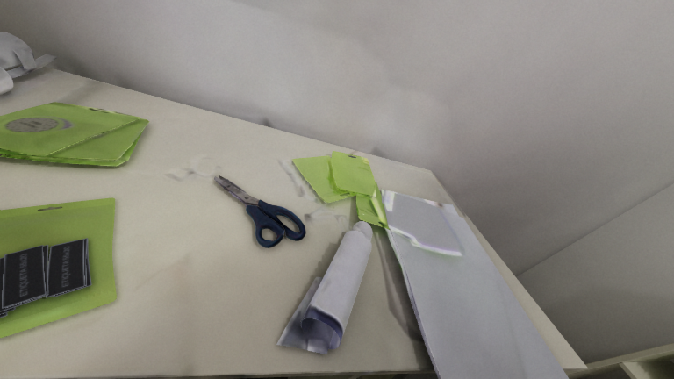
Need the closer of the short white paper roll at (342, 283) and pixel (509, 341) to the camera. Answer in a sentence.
Pretty sure it's the short white paper roll at (342, 283).
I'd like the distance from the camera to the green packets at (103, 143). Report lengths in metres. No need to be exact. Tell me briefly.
0.33 m, roughly.
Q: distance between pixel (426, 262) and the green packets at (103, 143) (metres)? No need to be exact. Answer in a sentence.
That's roughly 0.57 m.
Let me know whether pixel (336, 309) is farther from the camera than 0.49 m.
No
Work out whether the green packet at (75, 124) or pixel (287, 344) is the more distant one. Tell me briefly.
the green packet at (75, 124)
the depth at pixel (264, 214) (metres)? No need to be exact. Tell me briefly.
Around 0.34 m.
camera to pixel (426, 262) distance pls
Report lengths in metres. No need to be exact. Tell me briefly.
Maybe 0.37 m.
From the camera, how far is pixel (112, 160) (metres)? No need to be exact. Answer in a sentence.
The depth is 0.32 m.
